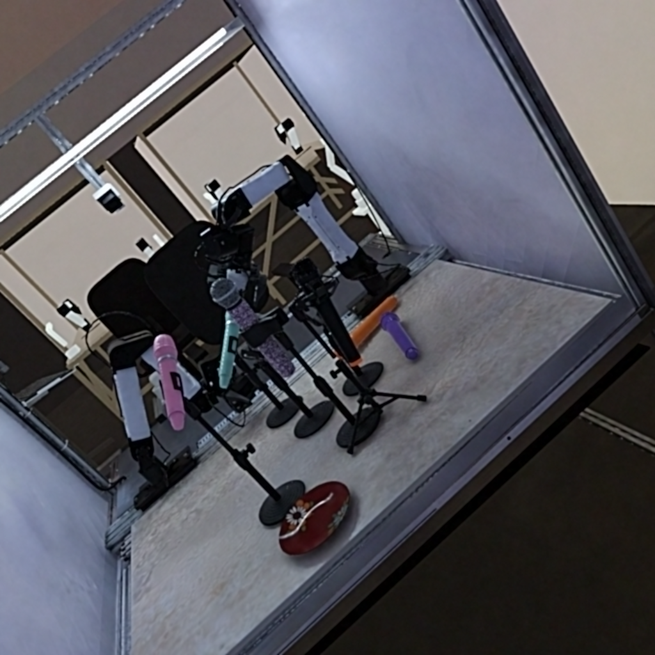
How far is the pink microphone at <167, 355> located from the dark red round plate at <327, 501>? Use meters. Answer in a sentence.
Measured in 3D, the distance from the pink microphone at <167, 355> to the dark red round plate at <327, 501> is 0.41 metres.
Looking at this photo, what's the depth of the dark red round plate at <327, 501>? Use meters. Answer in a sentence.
In this image, the depth of the dark red round plate at <327, 501> is roughly 1.18 metres.
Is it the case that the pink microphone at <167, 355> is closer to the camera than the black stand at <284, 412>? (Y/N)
Y
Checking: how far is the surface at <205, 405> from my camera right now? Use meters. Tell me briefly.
The surface at <205, 405> sits 1.71 metres from the camera.
